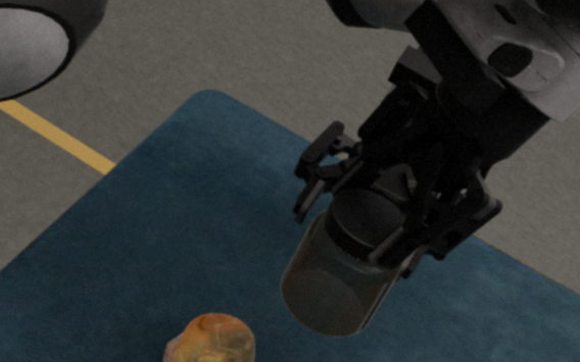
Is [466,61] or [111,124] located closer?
[466,61]

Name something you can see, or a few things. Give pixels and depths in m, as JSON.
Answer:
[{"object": "jar", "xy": [349, 294], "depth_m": 0.893}]

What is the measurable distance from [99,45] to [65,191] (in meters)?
0.564

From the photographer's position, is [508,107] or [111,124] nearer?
[508,107]

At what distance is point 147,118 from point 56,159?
11.66 inches

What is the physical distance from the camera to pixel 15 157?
240.9cm

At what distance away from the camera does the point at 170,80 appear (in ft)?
9.299

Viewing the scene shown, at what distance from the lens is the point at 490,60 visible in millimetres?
773

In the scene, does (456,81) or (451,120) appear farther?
(451,120)

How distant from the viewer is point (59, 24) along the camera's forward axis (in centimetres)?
49.1

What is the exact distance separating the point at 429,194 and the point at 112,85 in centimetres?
196.4

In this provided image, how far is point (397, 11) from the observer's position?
1058 millimetres

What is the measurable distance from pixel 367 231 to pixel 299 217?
3.87 inches

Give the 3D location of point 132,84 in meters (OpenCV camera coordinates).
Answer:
(-0.370, -0.228, 2.762)

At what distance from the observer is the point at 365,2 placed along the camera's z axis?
1.069m

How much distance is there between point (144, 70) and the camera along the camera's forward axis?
2.823 m

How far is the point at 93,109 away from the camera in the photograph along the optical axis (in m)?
2.630

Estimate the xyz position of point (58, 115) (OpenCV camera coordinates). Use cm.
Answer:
(-50.4, -14.2, 256.7)
